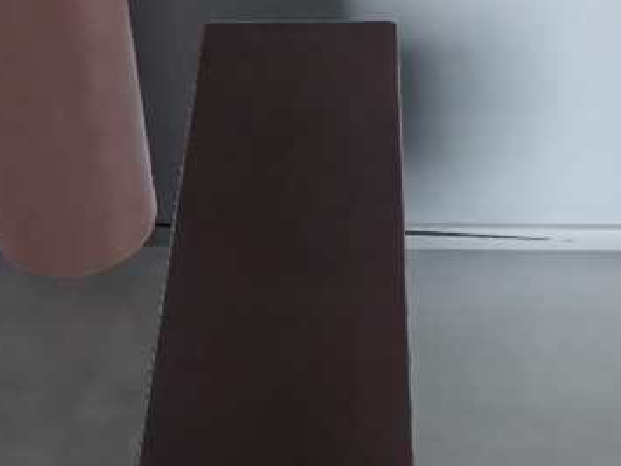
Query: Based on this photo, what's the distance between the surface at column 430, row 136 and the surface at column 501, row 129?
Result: The distance of the surface at column 430, row 136 from the surface at column 501, row 129 is about 0.5in.
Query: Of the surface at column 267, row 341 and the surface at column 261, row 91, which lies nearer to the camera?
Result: Of the surface at column 267, row 341 and the surface at column 261, row 91, the shallower in depth is the surface at column 267, row 341.
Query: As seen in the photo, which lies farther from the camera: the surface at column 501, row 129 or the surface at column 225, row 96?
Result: As for the surface at column 501, row 129 and the surface at column 225, row 96, the farther away is the surface at column 501, row 129.
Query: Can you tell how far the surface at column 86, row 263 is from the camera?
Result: The camera depth at the surface at column 86, row 263 is 8.5in.
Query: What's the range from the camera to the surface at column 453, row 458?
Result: The camera is separated from the surface at column 453, row 458 by 8.3in.
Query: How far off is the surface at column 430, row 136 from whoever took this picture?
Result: The z-distance from the camera to the surface at column 430, row 136 is 9.1in.
